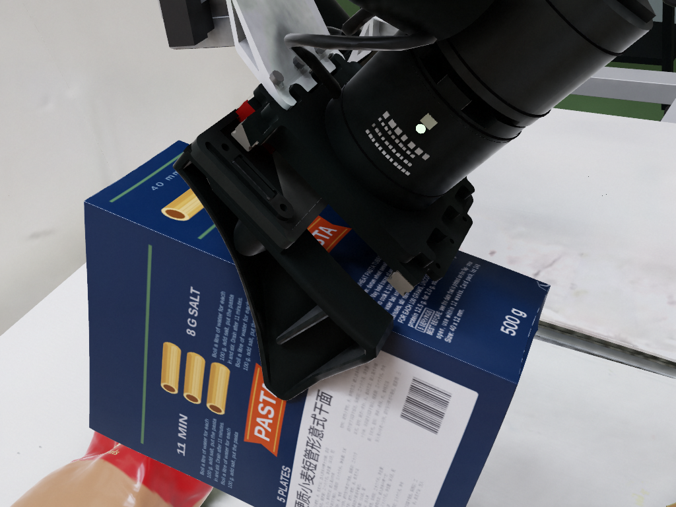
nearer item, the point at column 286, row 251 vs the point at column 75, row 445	the point at column 286, row 251
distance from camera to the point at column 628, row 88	40 in
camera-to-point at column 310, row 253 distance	12 in
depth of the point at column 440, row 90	10 in
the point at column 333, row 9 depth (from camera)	21 in
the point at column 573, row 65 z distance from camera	10 in
